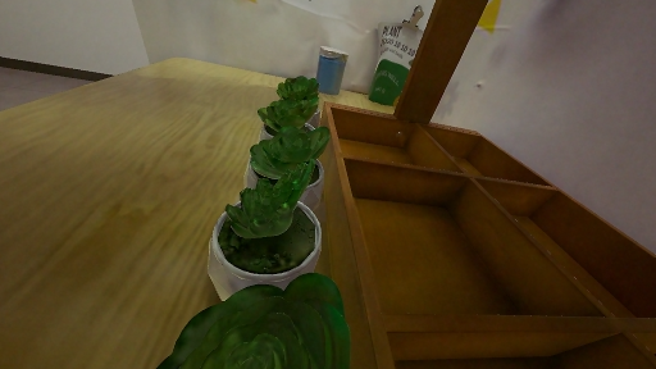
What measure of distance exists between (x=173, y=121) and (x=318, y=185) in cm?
23.2

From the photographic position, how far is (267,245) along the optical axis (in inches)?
4.35

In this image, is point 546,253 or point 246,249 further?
point 546,253

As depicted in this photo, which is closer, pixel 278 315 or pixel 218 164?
pixel 278 315

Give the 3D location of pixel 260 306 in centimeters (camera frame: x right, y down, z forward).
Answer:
(-2.2, 3.9, 6.9)

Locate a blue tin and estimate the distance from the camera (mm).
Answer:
(331, 81), 492 mm

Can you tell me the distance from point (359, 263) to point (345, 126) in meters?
0.237

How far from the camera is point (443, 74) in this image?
279mm

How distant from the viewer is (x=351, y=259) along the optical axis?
0.112 m

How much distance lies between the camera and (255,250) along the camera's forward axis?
0.106m

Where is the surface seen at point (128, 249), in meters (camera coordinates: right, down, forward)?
(-0.127, 0.041, 0.137)

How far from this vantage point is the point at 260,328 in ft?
0.215

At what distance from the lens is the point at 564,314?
0.424ft

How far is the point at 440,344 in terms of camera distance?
0.100m

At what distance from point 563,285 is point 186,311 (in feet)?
0.730

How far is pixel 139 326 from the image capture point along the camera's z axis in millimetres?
108

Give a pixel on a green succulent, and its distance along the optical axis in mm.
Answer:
(263, 241), 112 mm

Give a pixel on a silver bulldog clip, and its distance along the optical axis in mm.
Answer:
[418,16], 439 mm

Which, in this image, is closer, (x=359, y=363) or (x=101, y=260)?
(x=359, y=363)

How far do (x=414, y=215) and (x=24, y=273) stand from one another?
269 millimetres
